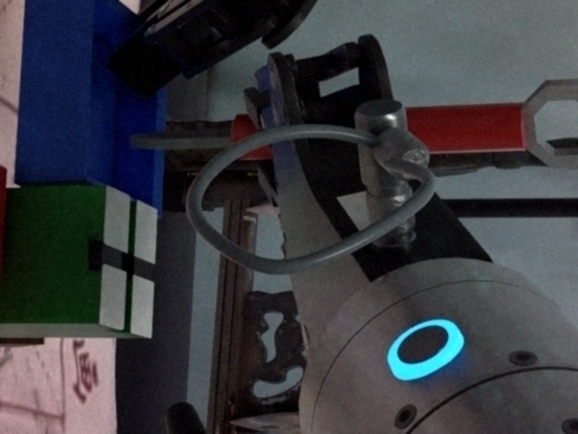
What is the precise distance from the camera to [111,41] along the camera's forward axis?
50.7 centimetres

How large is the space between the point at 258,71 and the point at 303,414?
0.130 metres

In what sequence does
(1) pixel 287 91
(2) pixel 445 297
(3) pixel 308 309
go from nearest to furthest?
1. (2) pixel 445 297
2. (1) pixel 287 91
3. (3) pixel 308 309

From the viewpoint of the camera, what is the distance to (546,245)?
0.742 metres

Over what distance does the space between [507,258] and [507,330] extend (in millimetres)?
469

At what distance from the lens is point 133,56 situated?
0.493 metres

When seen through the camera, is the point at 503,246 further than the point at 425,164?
Yes

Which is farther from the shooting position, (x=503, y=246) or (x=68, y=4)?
(x=503, y=246)

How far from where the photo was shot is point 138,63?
0.494 meters

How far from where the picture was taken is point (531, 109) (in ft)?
1.400

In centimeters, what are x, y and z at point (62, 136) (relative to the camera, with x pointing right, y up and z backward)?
(-6.3, 2.2, -45.3)

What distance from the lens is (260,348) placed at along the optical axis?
0.630 metres

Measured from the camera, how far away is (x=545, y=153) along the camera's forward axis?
1.423 feet

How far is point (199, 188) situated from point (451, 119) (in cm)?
15.9

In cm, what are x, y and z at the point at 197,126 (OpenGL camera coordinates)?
(-3.5, 3.5, -62.9)

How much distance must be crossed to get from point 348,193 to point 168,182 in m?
0.326

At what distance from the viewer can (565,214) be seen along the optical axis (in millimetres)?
601
